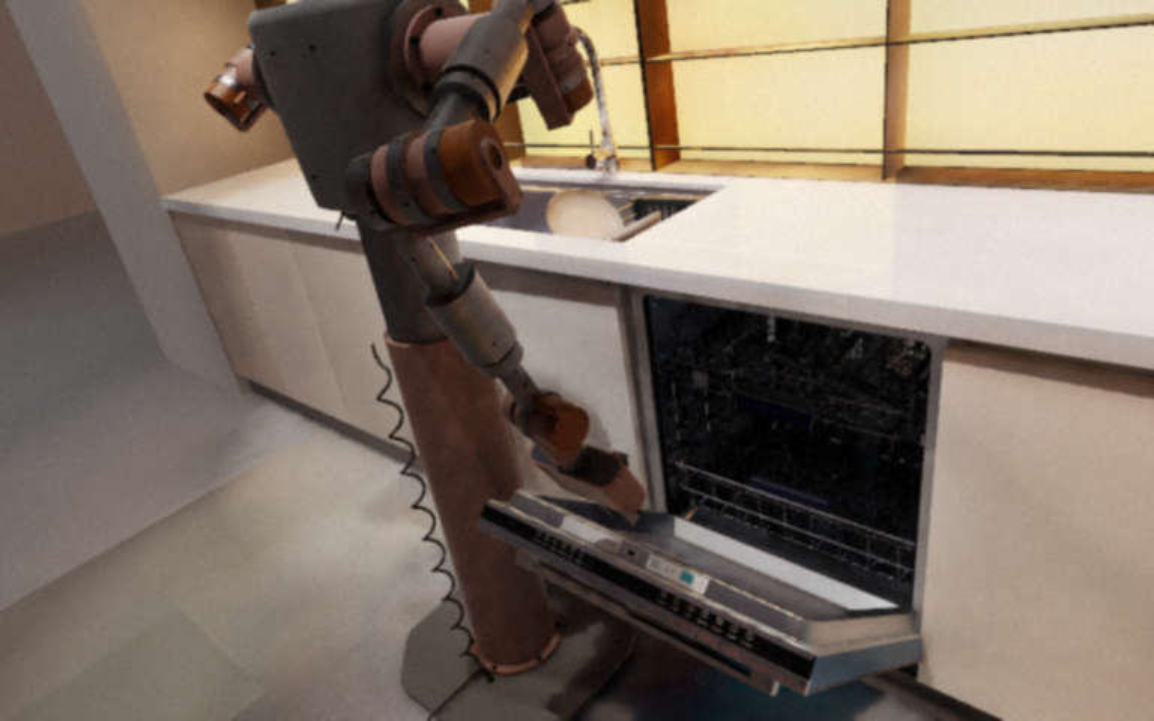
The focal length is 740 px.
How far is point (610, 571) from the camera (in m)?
1.09
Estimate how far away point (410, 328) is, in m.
1.26
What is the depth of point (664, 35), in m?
1.86
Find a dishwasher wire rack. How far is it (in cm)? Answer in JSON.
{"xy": [857, 386], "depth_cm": 147.4}
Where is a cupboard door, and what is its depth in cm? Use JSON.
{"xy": [266, 259], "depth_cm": 238.5}
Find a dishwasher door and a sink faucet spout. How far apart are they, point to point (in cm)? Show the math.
Dishwasher door: pixel (824, 621), depth ~ 96.3 cm
Sink faucet spout: pixel (600, 83), depth ~ 186.8 cm
Gap across the image ~ 106.6 cm
Depth gap = 186.8 - 96.3 = 90.5 cm
Distance = sqrt(gap across the image**2 + depth gap**2) = sqrt(106.6**2 + 90.5**2) = 139.8 cm
